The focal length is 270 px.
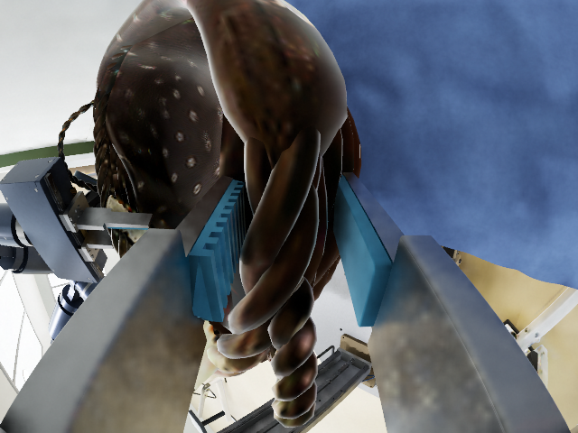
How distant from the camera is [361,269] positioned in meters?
0.049

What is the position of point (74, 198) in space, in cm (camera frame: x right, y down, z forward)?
(-22.1, -1.8, 21.5)

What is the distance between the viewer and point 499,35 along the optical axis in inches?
3.67

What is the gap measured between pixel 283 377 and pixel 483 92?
167mm

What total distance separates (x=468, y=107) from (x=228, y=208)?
0.145 m

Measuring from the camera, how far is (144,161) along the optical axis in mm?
271

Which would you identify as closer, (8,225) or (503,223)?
(503,223)

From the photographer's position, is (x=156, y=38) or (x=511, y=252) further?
(x=156, y=38)

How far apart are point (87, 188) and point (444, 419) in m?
0.339

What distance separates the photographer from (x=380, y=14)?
14.1cm

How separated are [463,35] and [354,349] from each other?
949 millimetres

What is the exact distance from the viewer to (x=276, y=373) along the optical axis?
0.222 feet

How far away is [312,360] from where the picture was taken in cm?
7.0

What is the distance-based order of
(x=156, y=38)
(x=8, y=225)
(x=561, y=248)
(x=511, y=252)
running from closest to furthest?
(x=561, y=248), (x=511, y=252), (x=156, y=38), (x=8, y=225)

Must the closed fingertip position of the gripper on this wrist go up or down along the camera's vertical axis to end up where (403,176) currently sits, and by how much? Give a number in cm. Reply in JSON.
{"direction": "up", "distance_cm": 1.8}

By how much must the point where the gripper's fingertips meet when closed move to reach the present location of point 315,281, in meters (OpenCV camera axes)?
(0.009, 0.031, 0.006)

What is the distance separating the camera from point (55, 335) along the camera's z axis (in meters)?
0.438

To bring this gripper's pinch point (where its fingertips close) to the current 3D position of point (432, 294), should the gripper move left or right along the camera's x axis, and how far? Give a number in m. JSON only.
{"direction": "right", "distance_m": 0.017}

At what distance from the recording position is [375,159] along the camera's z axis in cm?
17.1

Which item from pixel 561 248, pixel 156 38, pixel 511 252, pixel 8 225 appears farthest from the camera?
pixel 8 225

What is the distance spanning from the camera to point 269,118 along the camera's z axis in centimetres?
5.3

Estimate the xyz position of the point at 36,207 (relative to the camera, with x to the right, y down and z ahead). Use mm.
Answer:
(-250, -9, 184)

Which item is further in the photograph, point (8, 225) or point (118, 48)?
point (8, 225)

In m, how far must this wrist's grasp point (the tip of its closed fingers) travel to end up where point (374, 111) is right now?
0.116

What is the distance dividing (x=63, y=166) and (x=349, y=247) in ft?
0.942

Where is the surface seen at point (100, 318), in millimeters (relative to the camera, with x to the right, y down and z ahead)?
(-19, 10, 21)

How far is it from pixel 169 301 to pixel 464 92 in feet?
0.549
